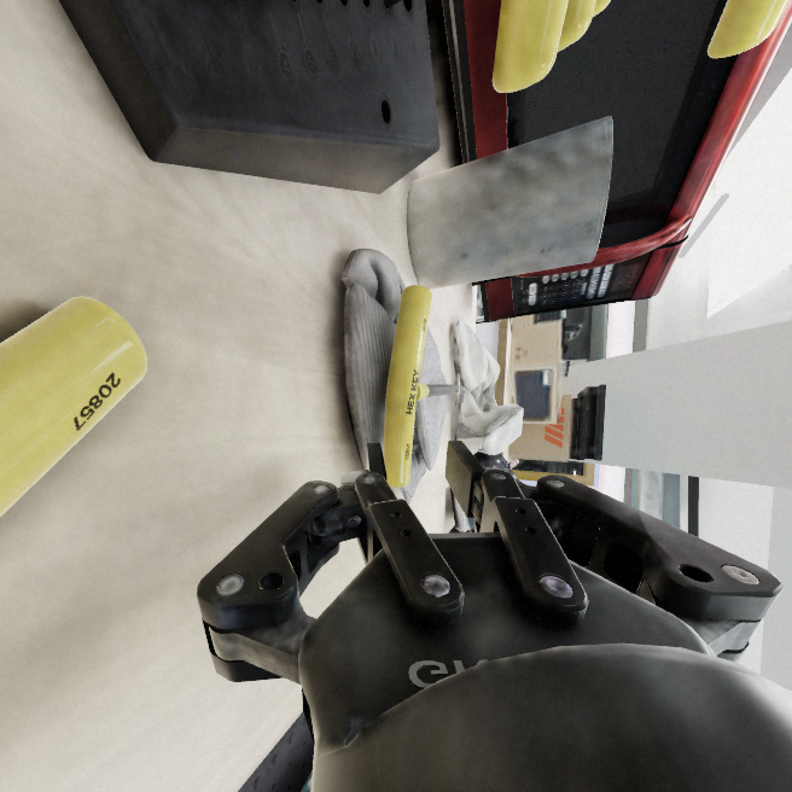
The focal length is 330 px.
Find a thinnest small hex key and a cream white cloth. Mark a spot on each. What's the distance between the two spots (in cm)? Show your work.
Thinnest small hex key: at (519, 33), depth ≈ 7.6 cm
Cream white cloth: at (475, 361), depth ≈ 51.9 cm
Gap in the image plane ≈ 15.4 cm
Depth gap = 51.9 - 7.6 = 44.3 cm
Total distance = sqrt(gap in the image plane^2 + depth gap^2) = sqrt(15.4^2 + 44.3^2) = 46.9 cm
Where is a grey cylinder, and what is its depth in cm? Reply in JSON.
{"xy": [453, 233], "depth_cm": 29.0}
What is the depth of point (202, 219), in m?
0.118
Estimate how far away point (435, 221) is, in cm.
29.2
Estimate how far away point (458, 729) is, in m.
0.034
